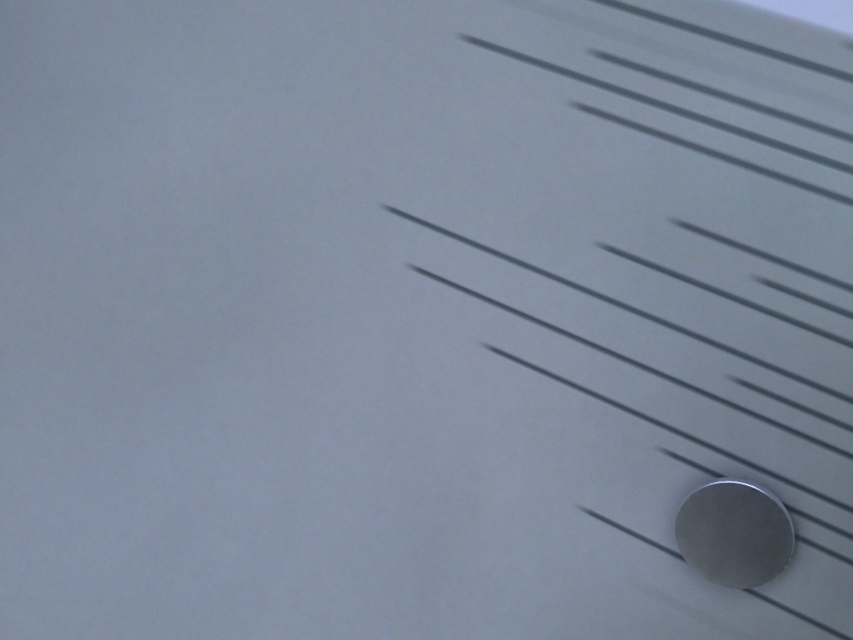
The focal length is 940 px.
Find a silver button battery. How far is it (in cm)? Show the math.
Location: (744, 534)
Edges: (674, 533), (793, 533)
Size in the image = 793 − 674 = 119 px
True size ≈ 2.0 cm
Distance = focal length × true size / size in the image = 940 × 2.0 / 119 = 15.8 cm
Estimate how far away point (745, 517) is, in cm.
16.3
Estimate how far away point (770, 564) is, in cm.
16.2
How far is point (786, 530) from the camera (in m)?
0.16
